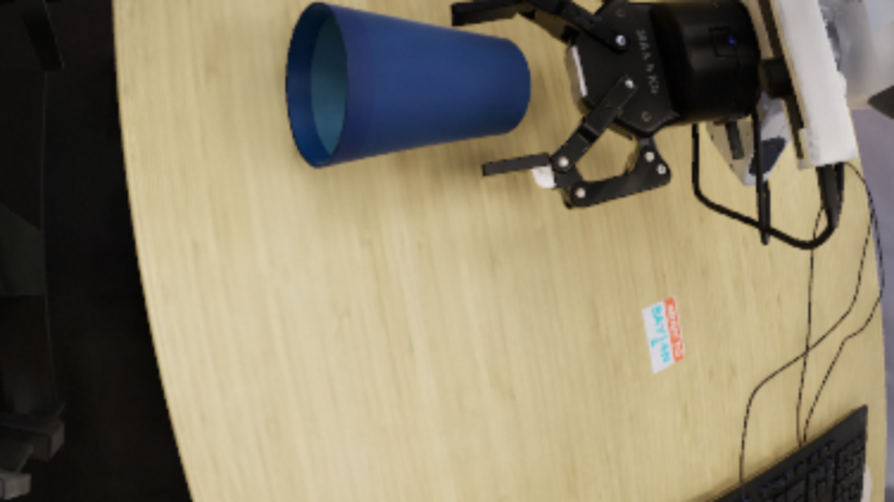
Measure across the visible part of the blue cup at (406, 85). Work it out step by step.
Actual size ≈ 13.9 cm
Edges: (285, 85), (529, 85)
Apparent size = 529 - 285 = 244 px
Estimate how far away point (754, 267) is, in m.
0.506
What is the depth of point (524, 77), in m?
0.345
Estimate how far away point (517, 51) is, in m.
0.350
